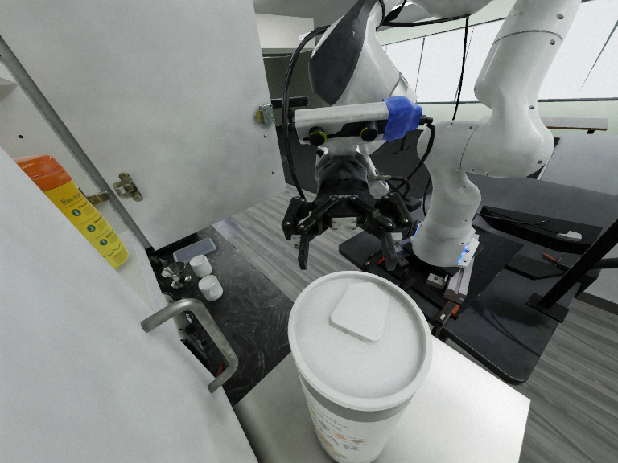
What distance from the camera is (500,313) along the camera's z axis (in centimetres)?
56.1

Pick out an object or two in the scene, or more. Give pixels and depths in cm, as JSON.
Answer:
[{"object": "white mug", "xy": [199, 269], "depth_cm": 99.6}, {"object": "white container", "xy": [372, 321], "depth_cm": 11.7}, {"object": "steel coffee dripper", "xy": [169, 271], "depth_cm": 99.9}]

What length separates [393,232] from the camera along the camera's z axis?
226 mm

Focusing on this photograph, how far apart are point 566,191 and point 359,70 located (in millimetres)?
1406

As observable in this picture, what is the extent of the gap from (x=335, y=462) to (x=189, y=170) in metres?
0.543

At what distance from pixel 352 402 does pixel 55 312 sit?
0.109 m

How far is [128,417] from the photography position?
0.210ft

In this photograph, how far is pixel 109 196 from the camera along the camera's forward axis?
0.386m

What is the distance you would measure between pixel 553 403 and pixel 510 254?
4.043ft

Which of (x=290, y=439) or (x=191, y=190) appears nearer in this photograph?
(x=290, y=439)

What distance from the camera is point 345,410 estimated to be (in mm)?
93

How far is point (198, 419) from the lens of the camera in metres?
0.116

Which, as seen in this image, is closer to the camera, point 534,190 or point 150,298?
point 150,298

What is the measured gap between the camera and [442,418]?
0.211 meters

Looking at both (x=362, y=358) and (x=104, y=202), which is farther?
(x=104, y=202)

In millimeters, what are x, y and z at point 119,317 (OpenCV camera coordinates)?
(-92, 41, 99)

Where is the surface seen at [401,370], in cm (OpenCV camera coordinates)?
(4.5, 6.7, 9.9)

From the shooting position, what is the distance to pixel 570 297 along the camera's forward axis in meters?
0.579
